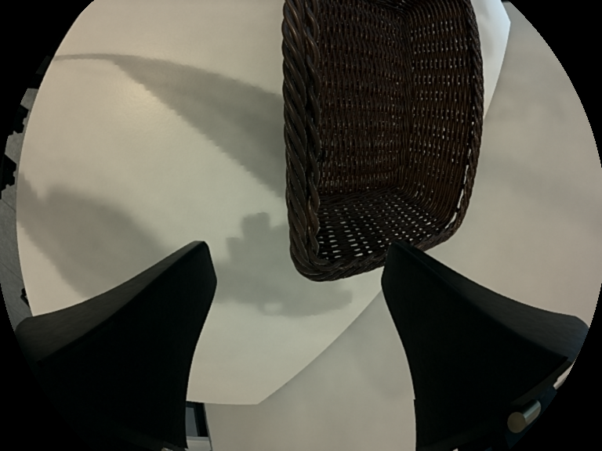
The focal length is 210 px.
Please tell me the depth of the surface at (483, 234) as seen from the camera. (in centimeters) Roughly is fine.
25 centimeters
Let me know the depth of the surface at (230, 423). (in centimeters) Roughly is fine.
50 centimeters
Which is nearer to us in this shot, the surface at (496, 246) or the dark brown woven basket at pixel (299, 202)?
the dark brown woven basket at pixel (299, 202)
Could you check if the surface at (158, 54) is closer to the camera than 5 centimeters?
no
Checking: how far is the surface at (230, 423) from the dark brown woven basket at pixel (299, 202)? (in centimeters) Roughly is fine.
87 centimeters
